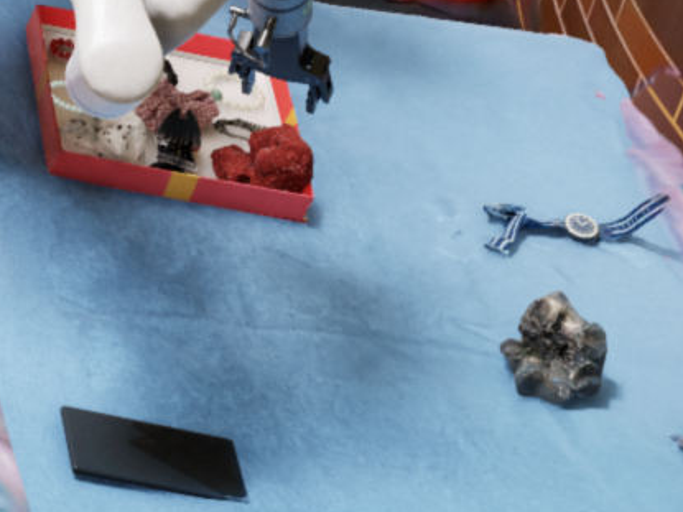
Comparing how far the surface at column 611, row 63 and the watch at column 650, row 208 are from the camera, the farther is the surface at column 611, row 63.
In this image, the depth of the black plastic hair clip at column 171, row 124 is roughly 2.90 m.
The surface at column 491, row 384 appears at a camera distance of 2.79 m.
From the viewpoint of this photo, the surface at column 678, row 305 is 3.01 m away.
